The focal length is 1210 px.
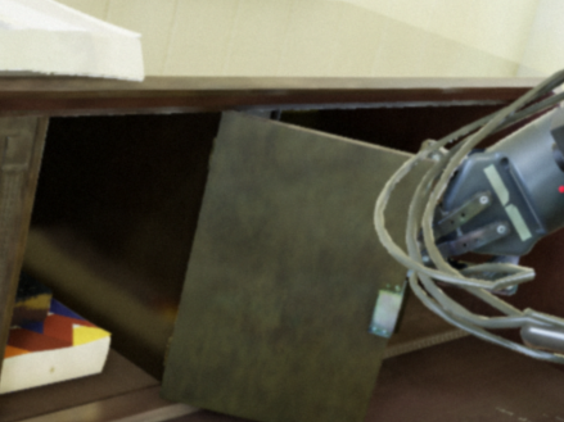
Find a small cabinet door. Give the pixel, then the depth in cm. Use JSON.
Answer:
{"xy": [278, 345], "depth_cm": 87.5}

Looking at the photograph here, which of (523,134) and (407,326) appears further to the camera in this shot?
(407,326)

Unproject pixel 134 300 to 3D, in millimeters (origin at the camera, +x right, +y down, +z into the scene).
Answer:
(-113, 69, 924)

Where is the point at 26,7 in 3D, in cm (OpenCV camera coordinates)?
(-15.6, -12.4, 73.9)

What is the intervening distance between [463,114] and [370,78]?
11.28 inches

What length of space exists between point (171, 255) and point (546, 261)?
41.3 cm

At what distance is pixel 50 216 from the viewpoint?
0.983 m

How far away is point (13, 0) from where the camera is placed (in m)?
0.751

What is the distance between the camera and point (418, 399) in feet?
3.304

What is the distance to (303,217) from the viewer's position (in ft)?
2.772

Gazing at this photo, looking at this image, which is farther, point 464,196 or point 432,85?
point 432,85

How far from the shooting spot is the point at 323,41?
3.365 ft

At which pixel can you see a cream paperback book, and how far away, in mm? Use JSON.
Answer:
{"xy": [54, 37], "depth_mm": 686}

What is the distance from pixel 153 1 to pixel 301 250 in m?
0.287

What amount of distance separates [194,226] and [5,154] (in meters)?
0.199

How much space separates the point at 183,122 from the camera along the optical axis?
0.873m

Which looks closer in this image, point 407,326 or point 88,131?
point 88,131

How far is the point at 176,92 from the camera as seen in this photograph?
2.539ft

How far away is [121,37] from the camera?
0.725 m
